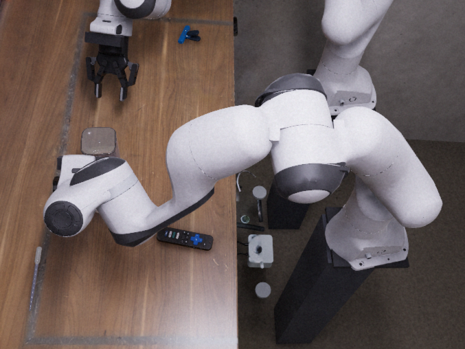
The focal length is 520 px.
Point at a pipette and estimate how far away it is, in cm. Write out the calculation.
Location: (39, 251)
Endpoints: (30, 311), (39, 246)
Size in pixels = sqrt((39 - 30)**2 + (311 - 246)**2) = 66 px
Physical size ~ 15.2 cm
Distance from the camera = focal length * physical size / size in pixels = 520 * 15.2 / 66 = 119.8 cm
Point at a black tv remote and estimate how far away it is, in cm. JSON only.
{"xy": [164, 235], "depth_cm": 129.5}
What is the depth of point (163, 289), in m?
1.244
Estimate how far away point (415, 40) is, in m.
2.143
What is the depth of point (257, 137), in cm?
79.1
